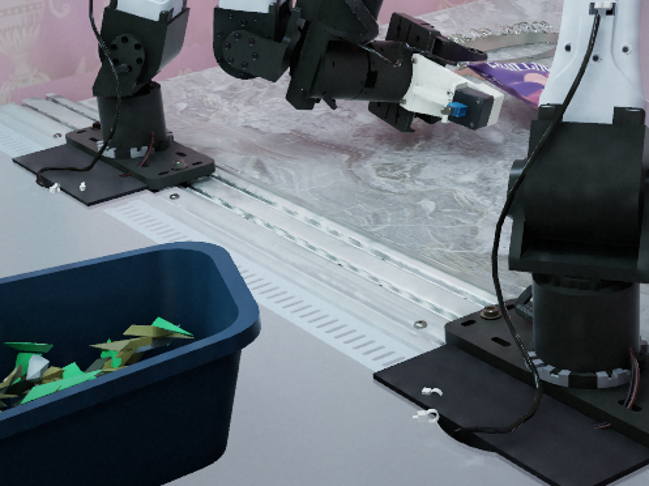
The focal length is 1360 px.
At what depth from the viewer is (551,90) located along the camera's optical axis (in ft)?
2.634

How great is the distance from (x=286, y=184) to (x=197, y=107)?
0.287 meters

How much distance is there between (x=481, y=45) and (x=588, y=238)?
815 millimetres

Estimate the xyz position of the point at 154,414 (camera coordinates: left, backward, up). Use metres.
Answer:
(0.092, -0.740, -0.093)

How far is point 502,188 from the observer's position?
3.808ft

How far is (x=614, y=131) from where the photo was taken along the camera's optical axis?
0.782 meters

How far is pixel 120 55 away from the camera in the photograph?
123.7 centimetres

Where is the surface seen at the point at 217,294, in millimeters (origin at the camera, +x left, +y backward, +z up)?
(65, -829, -31)

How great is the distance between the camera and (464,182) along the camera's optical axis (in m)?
1.183

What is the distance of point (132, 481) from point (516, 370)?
245 millimetres

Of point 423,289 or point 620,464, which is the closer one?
point 620,464

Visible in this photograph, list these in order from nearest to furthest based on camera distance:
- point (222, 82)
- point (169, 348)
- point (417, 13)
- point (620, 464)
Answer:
point (620, 464), point (169, 348), point (222, 82), point (417, 13)

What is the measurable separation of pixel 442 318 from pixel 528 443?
18.6 centimetres

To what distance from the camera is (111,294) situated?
861 mm

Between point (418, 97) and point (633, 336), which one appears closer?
point (633, 336)

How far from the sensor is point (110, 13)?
4.041 ft

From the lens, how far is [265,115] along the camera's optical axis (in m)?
1.418
